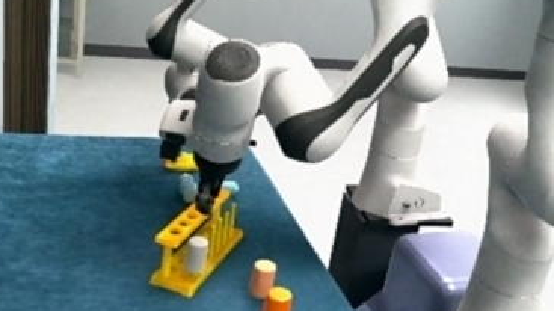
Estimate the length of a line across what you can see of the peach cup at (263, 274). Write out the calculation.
Physical size ≈ 6.7 cm
Edge pixels: (257, 298), (267, 259)
Size in pixels = √((267 − 257)² + (298 − 259)²) = 40 px
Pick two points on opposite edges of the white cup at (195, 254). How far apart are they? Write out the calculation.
Physical size ≈ 6.3 cm
Edge pixels: (193, 272), (198, 235)
Size in pixels = √((198 − 193)² + (272 − 235)²) = 37 px
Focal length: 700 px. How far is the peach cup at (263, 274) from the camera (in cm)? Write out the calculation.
Distance = focal length × physical size ÷ size in pixels = 700 × 6.7 ÷ 40 = 117.2 cm
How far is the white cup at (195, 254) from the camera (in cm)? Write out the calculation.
Distance = focal length × physical size ÷ size in pixels = 700 × 6.3 ÷ 37 = 119.2 cm
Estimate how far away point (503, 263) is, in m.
1.037
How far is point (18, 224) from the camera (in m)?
1.269
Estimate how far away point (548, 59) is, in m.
0.935
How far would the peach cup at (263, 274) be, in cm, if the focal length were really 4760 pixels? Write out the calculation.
Distance = focal length × physical size ÷ size in pixels = 4760 × 6.7 ÷ 40 = 797.3 cm
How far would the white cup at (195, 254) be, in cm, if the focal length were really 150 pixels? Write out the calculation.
Distance = focal length × physical size ÷ size in pixels = 150 × 6.3 ÷ 37 = 25.5 cm
